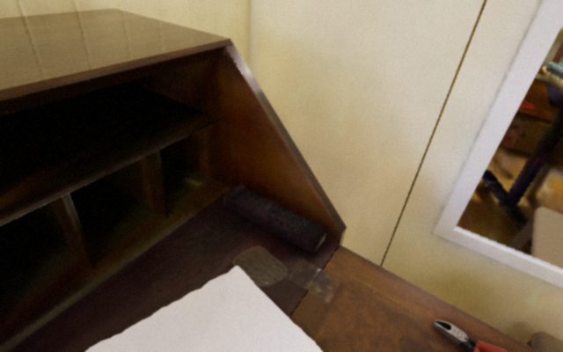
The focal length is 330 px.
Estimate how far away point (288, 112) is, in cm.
100.7
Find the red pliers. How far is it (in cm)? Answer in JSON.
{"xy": [472, 346], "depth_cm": 38.5}
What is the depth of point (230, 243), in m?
0.488
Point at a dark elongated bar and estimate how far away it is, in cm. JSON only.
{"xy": [248, 201], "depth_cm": 53.8}
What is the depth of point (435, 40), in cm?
70.4
